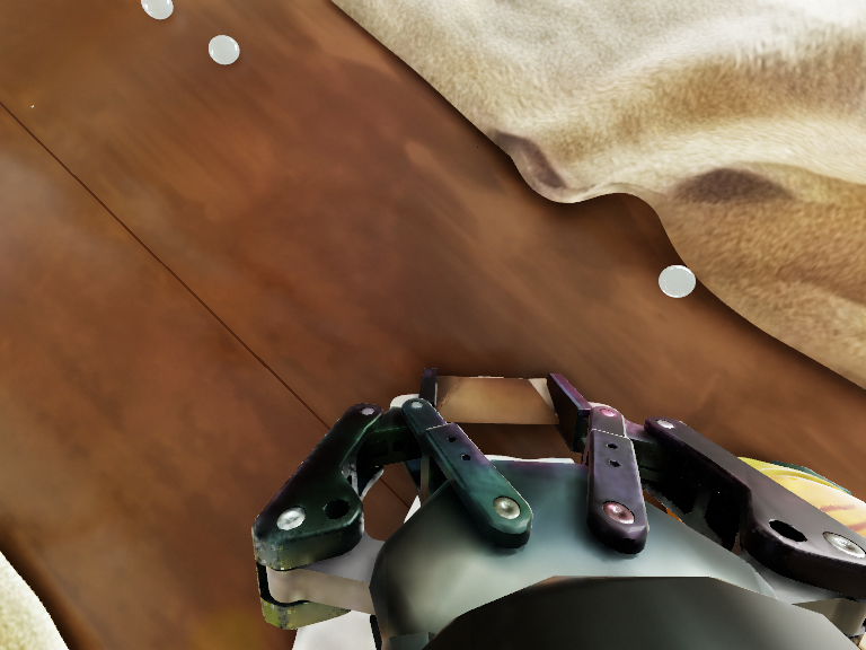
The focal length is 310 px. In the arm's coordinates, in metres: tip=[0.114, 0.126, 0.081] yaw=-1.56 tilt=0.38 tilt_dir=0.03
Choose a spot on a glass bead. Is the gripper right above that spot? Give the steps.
Glass bead: pixel (674, 281)
Spot straight below the gripper: (488, 384)
Gap right in the image: about 0.101 m
Gap up in the image: about 0.061 m
Image right, in the arm's axes = (cos(yaw), sin(yaw)) = (cos(-1.56), sin(-1.56)) = (0.011, -1.000)
Image up, in the arm's axes = (-sin(yaw), cos(yaw)) = (1.000, 0.011)
Move = gap right * image right + gap up * image up = 0.101 * (0.011, -1.000) + 0.061 * (1.000, 0.011) = (0.062, -0.100) m
Target = tip + move = (0.114, 0.126) + (0.062, -0.100) = (0.176, 0.026) m
Distance to move = sqrt(0.062^2 + (-0.100)^2) = 0.118 m
Lined up (within 0.02 m)? 0.118 >= 0.02, so no
